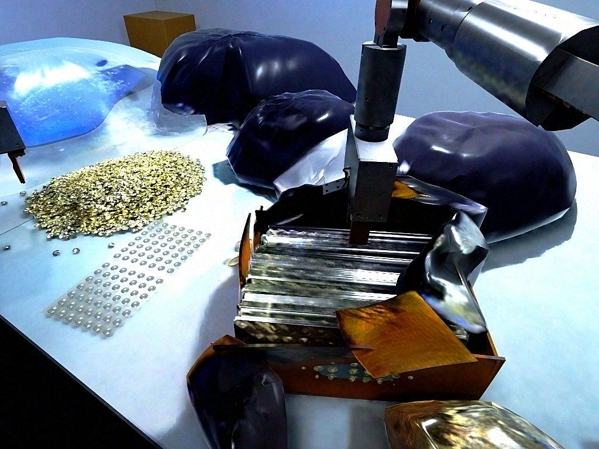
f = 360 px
What's the distance to the container seen at x=249, y=393 from the camera position? Use a full sentence.
From where the picture was taken, the container seen at x=249, y=393 is about 38.8 cm away.
Tell me which of the spot at pixel x=134, y=249 and the spot at pixel x=99, y=434 is more distant from the lens. Use a full sentence.
Between the spot at pixel x=99, y=434 and the spot at pixel x=134, y=249, the one that lies farther from the camera is the spot at pixel x=99, y=434.
Looking from the camera, how much further away is the spot at pixel x=31, y=355 than the spot at pixel x=272, y=183? Use a full sentence.
The spot at pixel x=31, y=355 is farther from the camera than the spot at pixel x=272, y=183 by 48.5 cm.
Can you estimate how far the spot at pixel x=272, y=183 is from the container seen at x=249, y=393? Use a full sentence.
The segment joining the container seen at x=249, y=393 and the spot at pixel x=272, y=183 has a length of 55.9 cm.
I'd like the distance from the camera to the spot at pixel x=168, y=156. Use a full sentence.
From where the picture was taken, the spot at pixel x=168, y=156 is about 101.7 cm away.
How far does the spot at pixel x=464, y=343 lie from the point of view of this shot? Use a full sentence.
Along the camera's viewing axis, the spot at pixel x=464, y=343 is 41.8 cm out.
Find the distance between the spot at pixel x=183, y=200 and the camera. Use a full sentence.
The distance between the lens and the spot at pixel x=183, y=200 is 85.4 cm.
how far is it the spot at pixel x=31, y=355 to the spot at pixel x=99, y=434
Use a full sentence.
Between the spot at pixel x=31, y=355 and the spot at pixel x=99, y=434, the distance is 46.4 cm.
